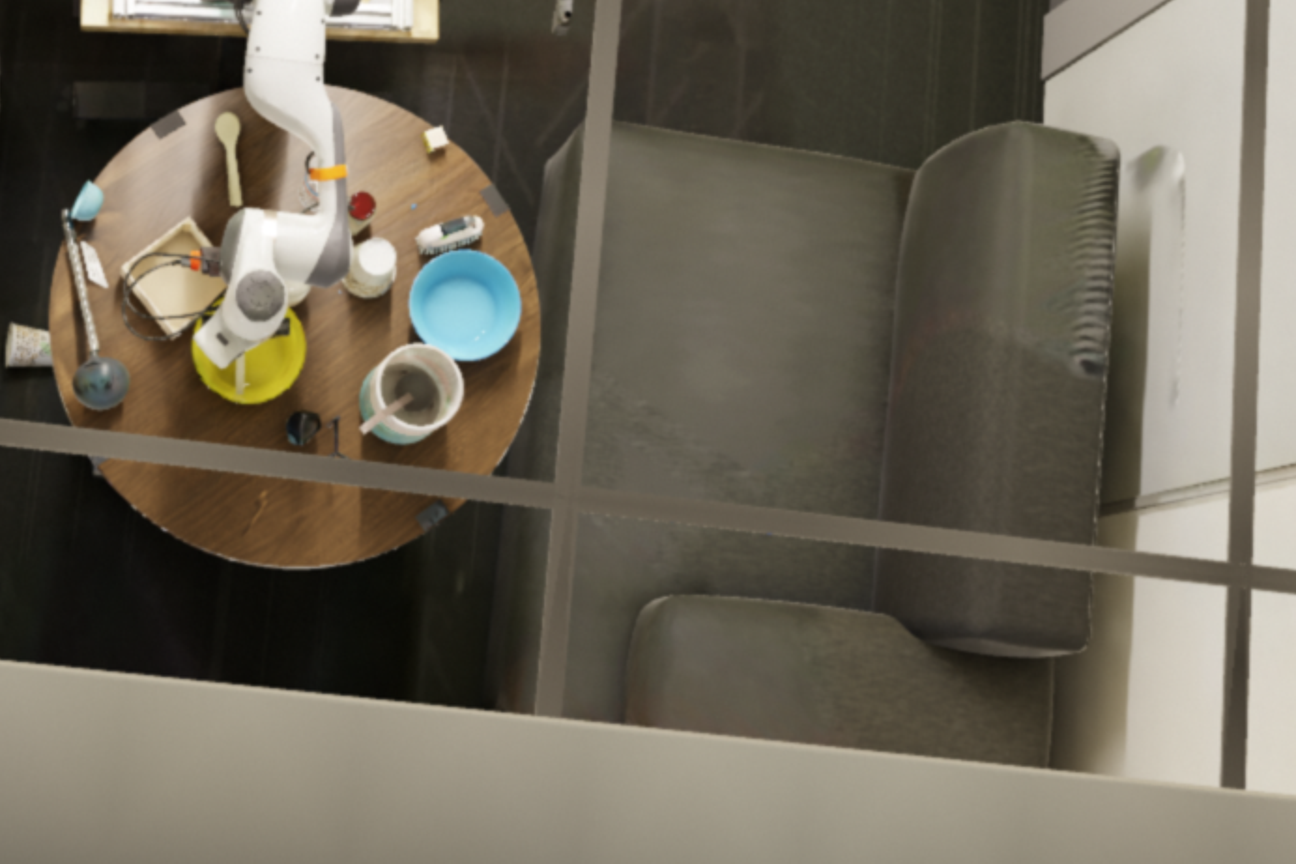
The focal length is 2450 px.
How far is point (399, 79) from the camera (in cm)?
499.2
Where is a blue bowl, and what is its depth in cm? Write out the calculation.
Pixel: (487, 302)
Endpoints: (409, 305), (521, 305)
Span in pixels = 521 - 409 = 112 px
Physical span: about 17.5 cm
Distance = focal length * physical span / span in pixels = 2450 * 17.5 / 112 = 382.8 cm
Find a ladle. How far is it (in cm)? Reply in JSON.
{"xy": [105, 382], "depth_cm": 370.0}
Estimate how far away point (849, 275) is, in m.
4.663
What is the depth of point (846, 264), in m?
4.667
